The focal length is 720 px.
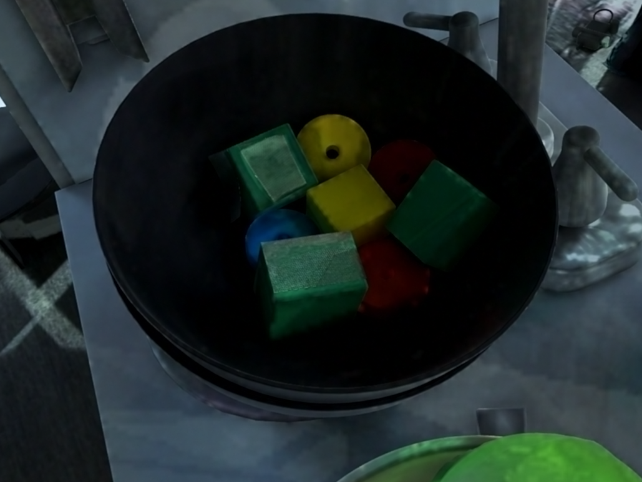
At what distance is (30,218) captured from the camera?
2029mm

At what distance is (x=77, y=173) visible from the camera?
422 mm

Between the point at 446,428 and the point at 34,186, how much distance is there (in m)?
1.601

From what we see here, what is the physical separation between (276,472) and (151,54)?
229 millimetres

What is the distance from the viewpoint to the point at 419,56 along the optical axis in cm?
31.2

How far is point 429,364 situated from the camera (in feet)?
0.887

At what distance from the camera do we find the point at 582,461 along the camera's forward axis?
0.153 m

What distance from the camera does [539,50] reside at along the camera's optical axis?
30.6cm

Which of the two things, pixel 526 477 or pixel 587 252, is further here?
pixel 587 252

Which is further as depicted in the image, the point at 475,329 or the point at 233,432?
the point at 233,432

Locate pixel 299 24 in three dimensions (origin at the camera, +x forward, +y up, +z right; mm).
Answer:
(311, 93, -9)

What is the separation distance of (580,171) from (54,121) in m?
0.273

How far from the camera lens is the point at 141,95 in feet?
0.932

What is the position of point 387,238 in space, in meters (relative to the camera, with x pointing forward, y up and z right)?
(0.325, 0.001, 0.030)

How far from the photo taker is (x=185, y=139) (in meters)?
0.314

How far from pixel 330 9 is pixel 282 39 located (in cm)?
10.7
